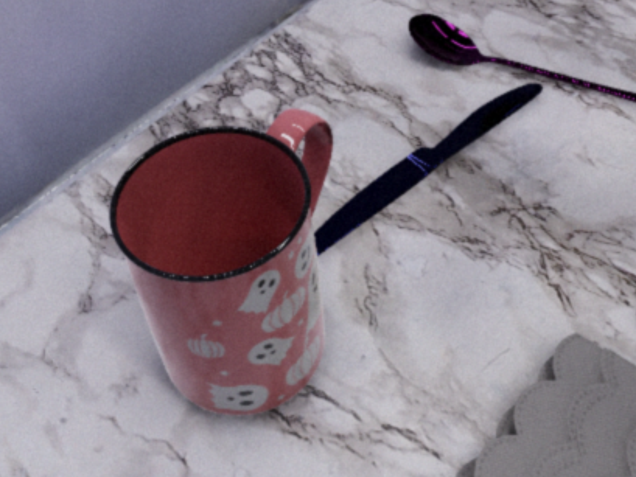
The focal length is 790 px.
(1) quick check: the pinkish-red cup or the purple utensil near <442, 44> closer to cam?
Solution: The pinkish-red cup.
(2) Report the depth value at the knife near <375, 201>. Answer in centimeters. No need to be exact.
Solution: 48 centimeters.
